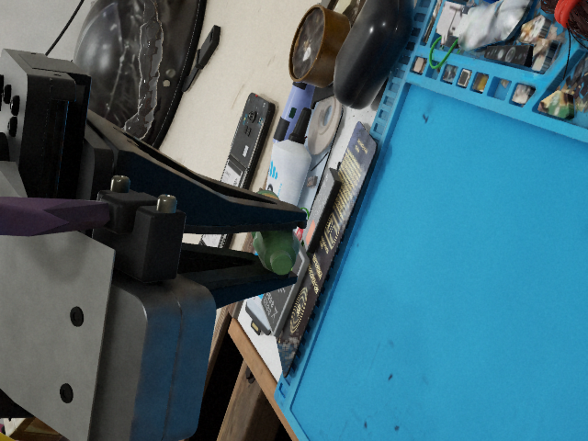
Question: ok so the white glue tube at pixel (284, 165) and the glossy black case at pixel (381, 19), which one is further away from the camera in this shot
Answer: Of the white glue tube at pixel (284, 165) and the glossy black case at pixel (381, 19), the one with the larger depth is the white glue tube.

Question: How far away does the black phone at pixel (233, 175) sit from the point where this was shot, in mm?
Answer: The black phone at pixel (233, 175) appears at a camera distance of 868 millimeters.

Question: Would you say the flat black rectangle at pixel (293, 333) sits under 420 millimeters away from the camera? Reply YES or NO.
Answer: NO

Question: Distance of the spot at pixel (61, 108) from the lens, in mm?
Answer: In camera coordinates, the spot at pixel (61, 108) has a depth of 280 millimeters.

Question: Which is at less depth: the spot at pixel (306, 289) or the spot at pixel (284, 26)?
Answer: Between the spot at pixel (306, 289) and the spot at pixel (284, 26), the lens is nearest to the spot at pixel (306, 289).

